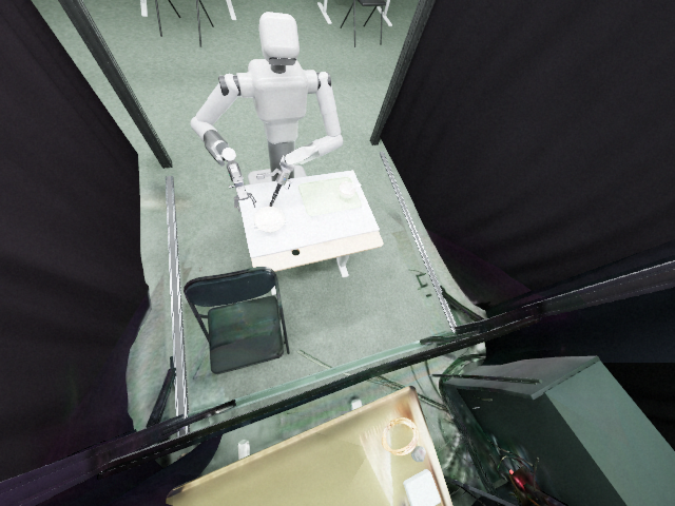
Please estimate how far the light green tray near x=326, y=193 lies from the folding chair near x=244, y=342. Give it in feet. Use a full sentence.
From the light green tray near x=326, y=193 to the folding chair near x=244, y=342 it is 3.4 feet.
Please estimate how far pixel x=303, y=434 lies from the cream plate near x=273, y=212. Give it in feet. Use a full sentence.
From pixel x=303, y=434 to the cream plate near x=273, y=212 it is 3.7 feet.
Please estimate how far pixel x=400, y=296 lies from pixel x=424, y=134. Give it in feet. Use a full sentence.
From pixel x=400, y=296 to pixel x=424, y=134 it is 4.5 feet.
